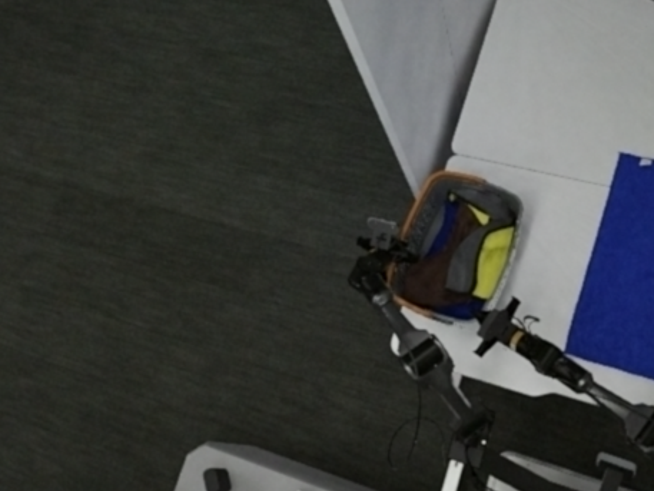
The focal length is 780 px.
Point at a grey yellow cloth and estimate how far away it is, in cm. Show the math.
Location: (467, 258)
Edge pixels: (479, 300), (481, 190)
Apparent span = √((481 − 479)² + (300 − 190)²) = 110 px
Actual span ≈ 28.6 cm
Distance = focal length × actual span / apparent span = 780 × 28.6 / 110 = 202.8 cm
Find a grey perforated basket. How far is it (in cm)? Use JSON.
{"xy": [432, 198], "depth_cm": 209.4}
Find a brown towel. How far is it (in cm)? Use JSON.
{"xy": [422, 278], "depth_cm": 202.8}
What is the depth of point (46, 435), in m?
3.109
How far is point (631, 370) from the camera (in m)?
1.949
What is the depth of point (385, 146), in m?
3.111
